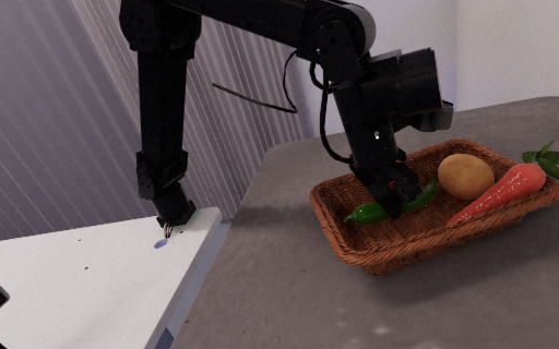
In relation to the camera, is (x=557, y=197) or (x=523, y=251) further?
(x=523, y=251)

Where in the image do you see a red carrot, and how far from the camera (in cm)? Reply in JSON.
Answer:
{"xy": [523, 176], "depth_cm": 31.6}

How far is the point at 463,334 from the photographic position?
275mm

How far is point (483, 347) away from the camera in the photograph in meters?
0.260

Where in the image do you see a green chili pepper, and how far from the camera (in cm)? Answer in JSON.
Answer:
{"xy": [365, 213], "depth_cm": 39.0}

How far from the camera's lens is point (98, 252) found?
2.001 ft

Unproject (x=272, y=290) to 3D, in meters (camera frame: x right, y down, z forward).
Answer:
(-0.006, 0.154, 0.397)

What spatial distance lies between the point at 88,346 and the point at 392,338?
14.98 inches

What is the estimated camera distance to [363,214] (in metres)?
0.390

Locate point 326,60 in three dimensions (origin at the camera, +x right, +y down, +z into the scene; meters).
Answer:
(0.051, -0.118, 0.286)

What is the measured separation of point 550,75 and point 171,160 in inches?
36.81

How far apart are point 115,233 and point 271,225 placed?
355 mm

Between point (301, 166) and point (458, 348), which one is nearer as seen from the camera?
point (458, 348)

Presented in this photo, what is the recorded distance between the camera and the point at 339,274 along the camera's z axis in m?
0.385

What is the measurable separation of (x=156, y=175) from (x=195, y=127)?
3.790ft

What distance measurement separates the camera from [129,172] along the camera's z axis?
6.488 feet

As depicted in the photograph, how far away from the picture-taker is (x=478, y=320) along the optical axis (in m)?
0.280

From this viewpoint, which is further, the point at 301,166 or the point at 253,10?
the point at 301,166

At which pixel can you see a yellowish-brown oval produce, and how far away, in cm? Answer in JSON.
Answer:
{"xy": [467, 171], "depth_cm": 37.6}

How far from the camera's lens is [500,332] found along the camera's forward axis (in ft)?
0.869
